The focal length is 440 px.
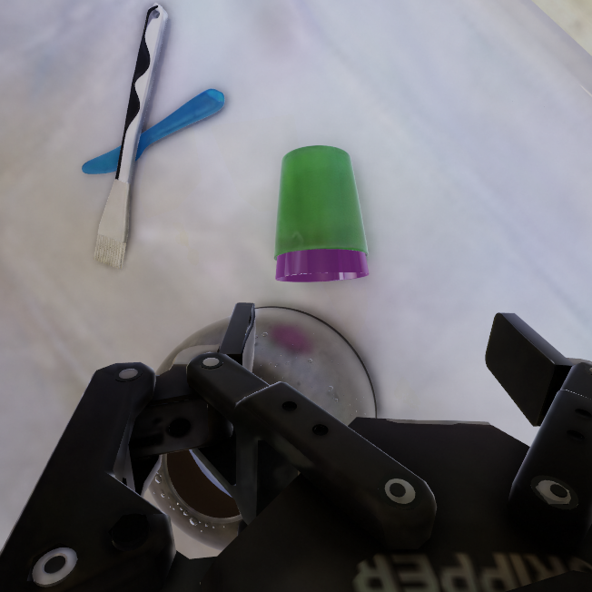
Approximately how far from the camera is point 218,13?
1.346 ft

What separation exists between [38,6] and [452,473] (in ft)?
1.522

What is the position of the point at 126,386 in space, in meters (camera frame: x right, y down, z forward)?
(-0.038, 0.020, 0.099)

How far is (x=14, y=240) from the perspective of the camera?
0.492 m

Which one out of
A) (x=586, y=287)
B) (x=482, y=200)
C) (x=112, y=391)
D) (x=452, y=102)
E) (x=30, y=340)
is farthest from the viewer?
(x=30, y=340)

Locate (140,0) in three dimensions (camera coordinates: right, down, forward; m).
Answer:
(-0.145, -0.276, 0.414)

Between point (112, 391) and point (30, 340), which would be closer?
point (112, 391)

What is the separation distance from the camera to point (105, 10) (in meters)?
0.404

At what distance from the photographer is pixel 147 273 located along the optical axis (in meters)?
0.451

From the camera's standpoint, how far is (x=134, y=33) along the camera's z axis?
0.429 meters

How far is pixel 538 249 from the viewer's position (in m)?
0.333

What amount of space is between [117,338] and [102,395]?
39.8 centimetres

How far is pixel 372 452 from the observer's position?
0.076m

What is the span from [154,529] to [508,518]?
0.057 m

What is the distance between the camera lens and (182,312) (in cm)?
44.3

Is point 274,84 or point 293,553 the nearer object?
point 293,553
